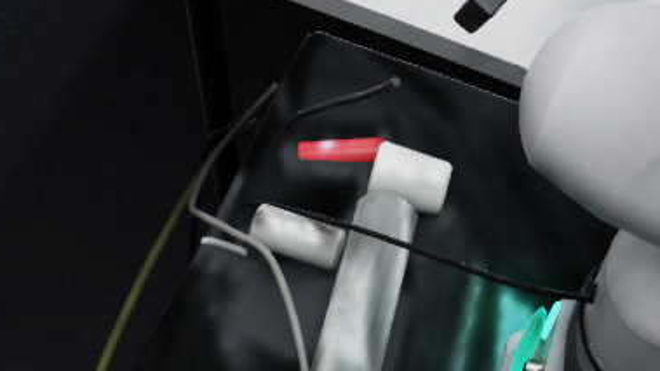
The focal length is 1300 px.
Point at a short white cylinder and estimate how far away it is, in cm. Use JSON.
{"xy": [420, 176], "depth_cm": 100.0}
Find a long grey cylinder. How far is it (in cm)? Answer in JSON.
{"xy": [354, 333], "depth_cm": 92.9}
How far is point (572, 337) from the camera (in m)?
0.814
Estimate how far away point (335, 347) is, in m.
0.925
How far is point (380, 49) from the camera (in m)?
2.049
